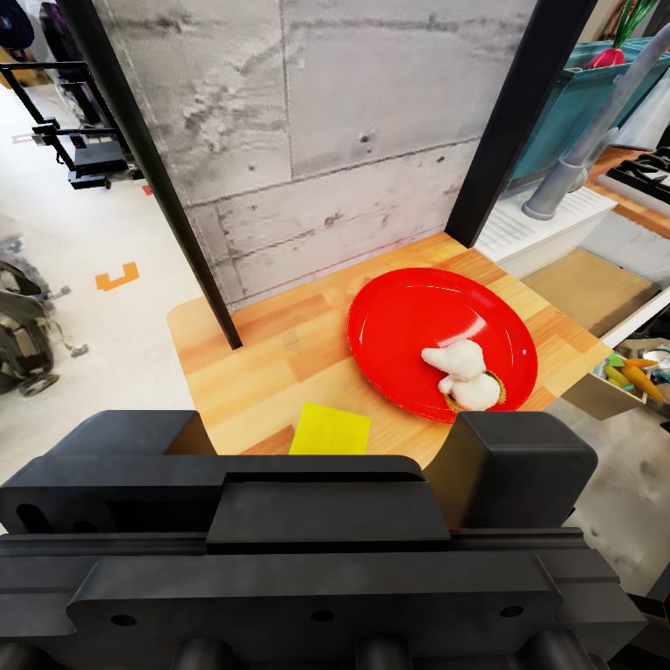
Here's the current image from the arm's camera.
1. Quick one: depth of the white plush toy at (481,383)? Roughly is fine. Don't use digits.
Twenty-two centimetres.
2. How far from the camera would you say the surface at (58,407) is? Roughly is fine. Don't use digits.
Eighty-one centimetres.
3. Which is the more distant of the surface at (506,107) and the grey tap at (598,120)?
The grey tap at (598,120).
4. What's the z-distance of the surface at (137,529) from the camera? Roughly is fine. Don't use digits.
Four centimetres.
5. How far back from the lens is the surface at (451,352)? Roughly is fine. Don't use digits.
Twenty-three centimetres.
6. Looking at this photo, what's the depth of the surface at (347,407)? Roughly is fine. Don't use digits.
Twenty-four centimetres.
